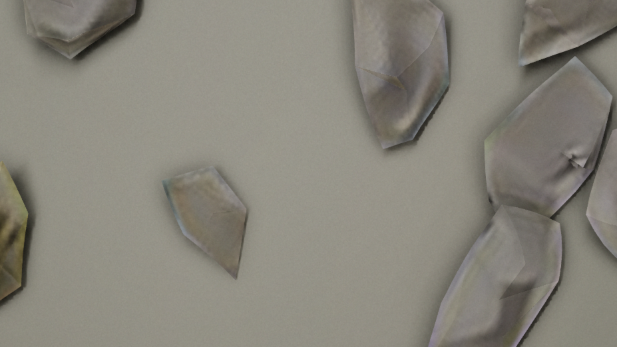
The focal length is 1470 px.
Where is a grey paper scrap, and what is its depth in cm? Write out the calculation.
Position in the image: (480, 329)
Edge pixels: (454, 276), (531, 322)
Apparent span = √((531 - 454)² + (322 - 276)²) = 90 px
Actual span ≈ 1.8 cm
Depth = focal length × actual span / apparent span = 1470 × 1.8 / 90 = 29.4 cm
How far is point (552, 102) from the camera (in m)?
0.289
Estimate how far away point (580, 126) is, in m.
0.289
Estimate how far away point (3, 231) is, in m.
0.292
